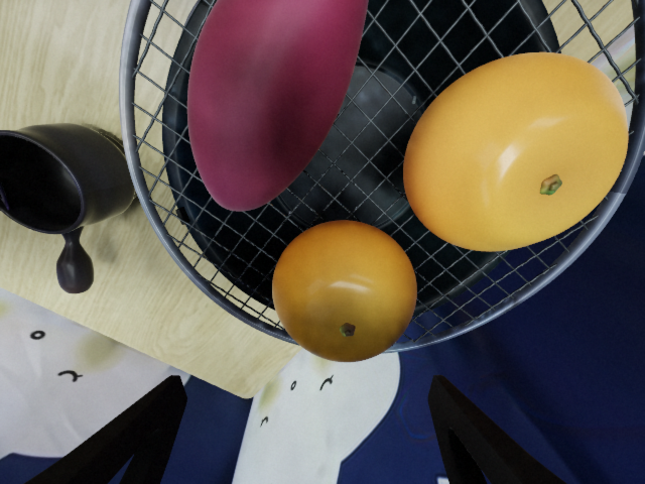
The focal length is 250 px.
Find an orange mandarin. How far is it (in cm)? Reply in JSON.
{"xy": [369, 289], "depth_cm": 10.7}
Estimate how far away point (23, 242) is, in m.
0.36
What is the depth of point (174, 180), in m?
0.15
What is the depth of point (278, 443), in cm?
34.0
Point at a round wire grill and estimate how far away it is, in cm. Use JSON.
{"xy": [130, 69], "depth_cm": 11.9}
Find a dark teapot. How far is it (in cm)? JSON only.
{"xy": [43, 174], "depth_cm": 29.5}
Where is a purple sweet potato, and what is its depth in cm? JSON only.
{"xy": [248, 93], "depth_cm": 8.0}
